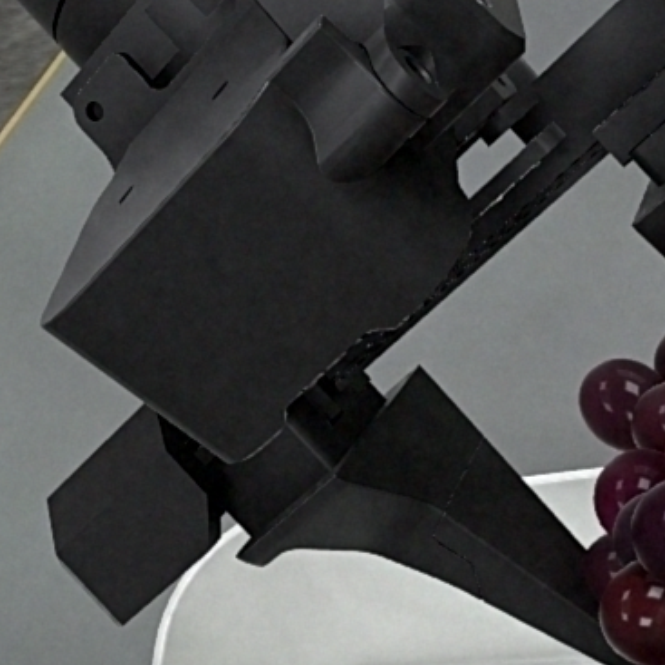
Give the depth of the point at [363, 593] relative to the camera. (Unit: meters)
0.397 m

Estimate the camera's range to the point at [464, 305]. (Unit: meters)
0.530 m

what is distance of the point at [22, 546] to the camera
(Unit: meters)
0.512 m

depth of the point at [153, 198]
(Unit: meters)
0.151 m

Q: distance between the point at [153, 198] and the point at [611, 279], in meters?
0.389 m

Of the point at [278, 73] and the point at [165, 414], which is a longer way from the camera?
the point at [165, 414]

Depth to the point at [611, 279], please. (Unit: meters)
0.516 m

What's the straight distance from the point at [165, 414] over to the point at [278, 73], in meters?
0.048 m

